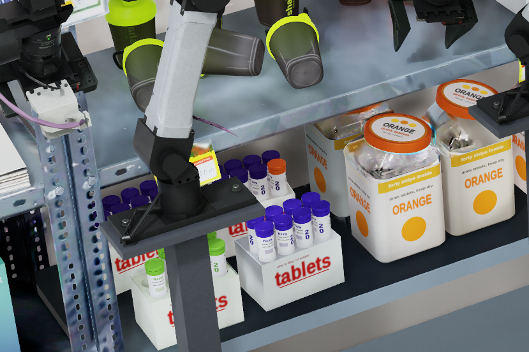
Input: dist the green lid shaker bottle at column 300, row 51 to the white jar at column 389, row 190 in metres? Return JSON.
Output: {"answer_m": 0.3}
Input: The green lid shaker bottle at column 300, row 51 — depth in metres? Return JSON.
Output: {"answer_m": 3.5}
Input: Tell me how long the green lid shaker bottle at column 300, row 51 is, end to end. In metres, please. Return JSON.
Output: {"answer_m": 0.1}
